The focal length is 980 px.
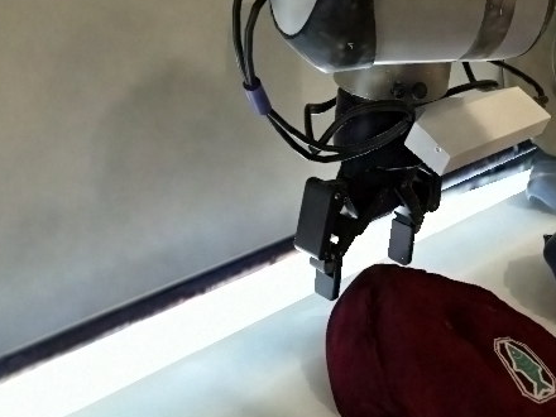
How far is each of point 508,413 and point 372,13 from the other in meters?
0.305

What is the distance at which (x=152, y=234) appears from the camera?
2.690 feet

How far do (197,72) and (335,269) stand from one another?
20.1 centimetres

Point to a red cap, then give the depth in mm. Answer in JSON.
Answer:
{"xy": [463, 402], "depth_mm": 673}

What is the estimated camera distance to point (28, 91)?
0.707 meters

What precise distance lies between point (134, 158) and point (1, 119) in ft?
0.395

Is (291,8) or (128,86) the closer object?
(291,8)

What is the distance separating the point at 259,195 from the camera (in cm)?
89.8

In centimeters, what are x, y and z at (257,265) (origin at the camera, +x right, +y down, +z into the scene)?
(-1.9, 5.3, 90.4)

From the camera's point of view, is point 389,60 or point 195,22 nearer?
point 389,60

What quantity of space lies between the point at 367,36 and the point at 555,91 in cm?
67.1

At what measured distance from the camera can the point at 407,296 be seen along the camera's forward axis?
2.360 feet

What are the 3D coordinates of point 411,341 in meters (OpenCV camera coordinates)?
(0.094, 0.094, 0.691)

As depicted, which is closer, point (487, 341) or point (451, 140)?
point (451, 140)

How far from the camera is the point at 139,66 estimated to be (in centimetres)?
76.7

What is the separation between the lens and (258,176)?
0.890 m

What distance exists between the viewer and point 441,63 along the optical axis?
69.4 centimetres

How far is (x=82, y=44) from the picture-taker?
72.9cm
